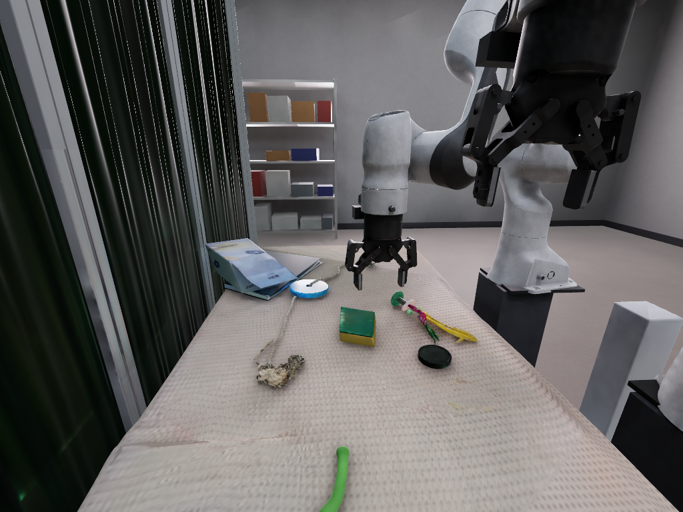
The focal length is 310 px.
| the green tube at pixel (330, 504) distance from the black round disc at pixel (433, 355) | 30cm |
| the colorful toy at pixel (395, 301) camera distance | 73cm |
| extra camera distance the knotted rope at pixel (291, 369) compared to the green tube at pixel (330, 504) | 19cm |
| depth of the blue disc at pixel (321, 287) | 81cm |
| the black round disc at pixel (433, 355) depth value | 55cm |
| camera-to-point at (281, 379) distance | 48cm |
